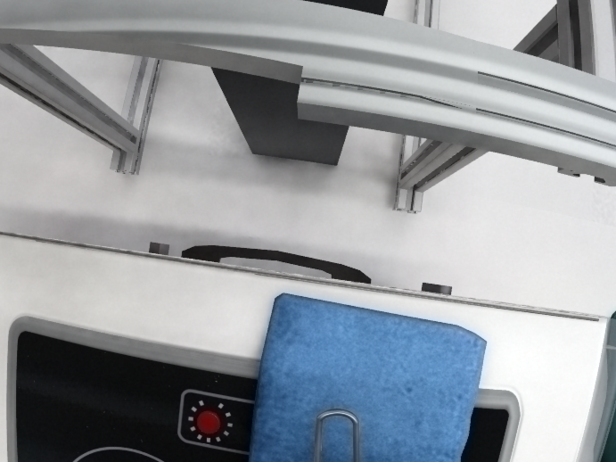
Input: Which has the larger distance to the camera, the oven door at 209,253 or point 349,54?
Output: The oven door at 209,253.
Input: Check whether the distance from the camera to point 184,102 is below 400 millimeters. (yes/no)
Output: No.
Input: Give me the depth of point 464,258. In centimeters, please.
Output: 75.5 centimeters.
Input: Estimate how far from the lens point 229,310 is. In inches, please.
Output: 8.8 inches.
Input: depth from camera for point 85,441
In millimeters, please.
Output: 214 millimeters.
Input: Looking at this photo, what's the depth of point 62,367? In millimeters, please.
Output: 216 millimeters.
